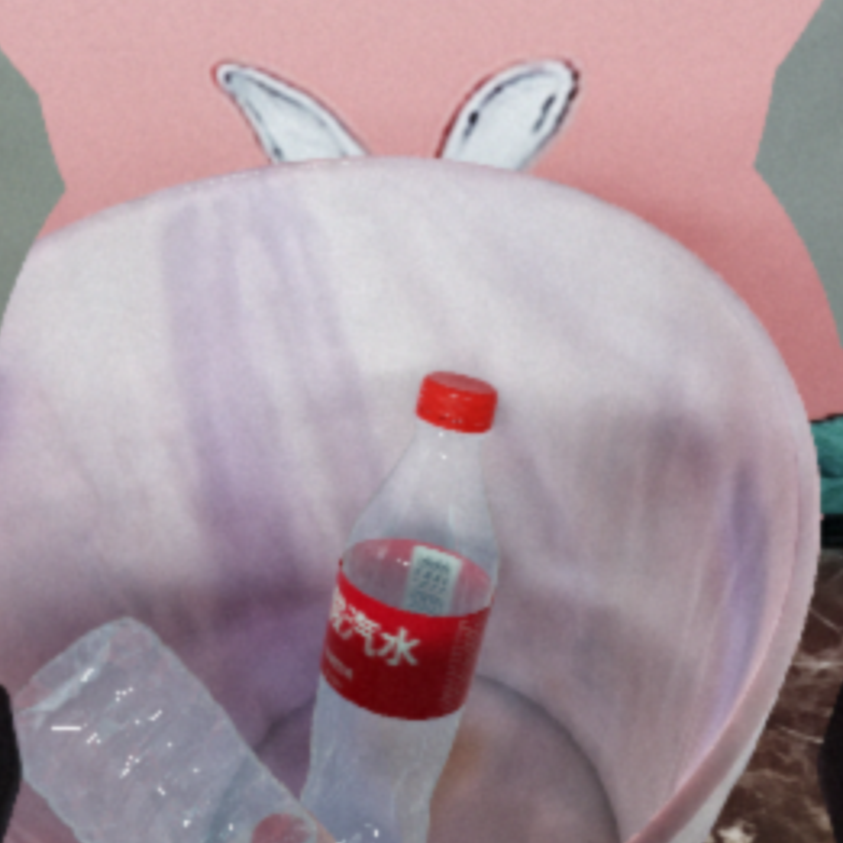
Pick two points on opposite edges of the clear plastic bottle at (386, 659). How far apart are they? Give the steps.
Real size ≈ 6.0 cm
Edges: (323, 644), (471, 681)
Size in the image = sqrt((471 - 323)^2 + (681 - 644)^2) = 153 px
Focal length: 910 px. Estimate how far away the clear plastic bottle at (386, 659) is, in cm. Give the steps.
Depth = focal length * real size / size in the image = 910 * 6.0 / 153 = 35.7 cm
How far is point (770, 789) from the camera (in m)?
0.435
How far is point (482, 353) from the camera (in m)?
0.341
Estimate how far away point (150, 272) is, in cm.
32.4
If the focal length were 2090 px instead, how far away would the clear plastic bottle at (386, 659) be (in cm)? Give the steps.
Depth = focal length * real size / size in the image = 2090 * 6.0 / 153 = 82.0 cm
